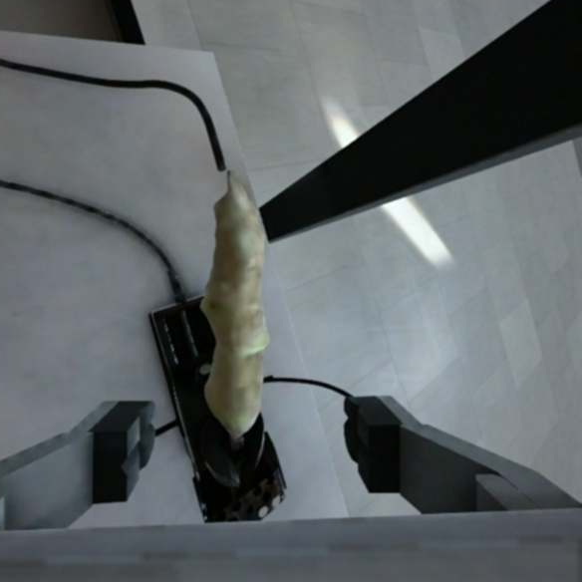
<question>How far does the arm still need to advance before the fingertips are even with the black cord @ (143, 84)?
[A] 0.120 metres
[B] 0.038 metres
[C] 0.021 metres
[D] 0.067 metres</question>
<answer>[A]</answer>
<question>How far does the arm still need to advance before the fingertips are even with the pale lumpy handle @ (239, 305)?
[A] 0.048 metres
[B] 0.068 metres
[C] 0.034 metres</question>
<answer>[B]</answer>
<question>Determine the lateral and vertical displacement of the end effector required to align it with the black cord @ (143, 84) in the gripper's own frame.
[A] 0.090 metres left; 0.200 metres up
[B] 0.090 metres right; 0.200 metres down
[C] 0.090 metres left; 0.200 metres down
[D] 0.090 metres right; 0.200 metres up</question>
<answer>[A]</answer>
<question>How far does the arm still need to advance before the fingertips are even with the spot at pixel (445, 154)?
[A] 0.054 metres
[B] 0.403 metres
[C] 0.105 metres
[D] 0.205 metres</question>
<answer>[A]</answer>
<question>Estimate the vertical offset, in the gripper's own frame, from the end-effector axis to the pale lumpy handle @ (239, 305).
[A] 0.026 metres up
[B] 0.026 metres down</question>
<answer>[A]</answer>
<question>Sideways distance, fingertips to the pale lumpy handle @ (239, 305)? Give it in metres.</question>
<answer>0.008 metres left</answer>
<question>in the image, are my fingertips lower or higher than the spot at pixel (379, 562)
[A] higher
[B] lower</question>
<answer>[A]</answer>
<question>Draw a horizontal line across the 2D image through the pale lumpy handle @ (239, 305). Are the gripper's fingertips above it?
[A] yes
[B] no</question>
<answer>[B]</answer>
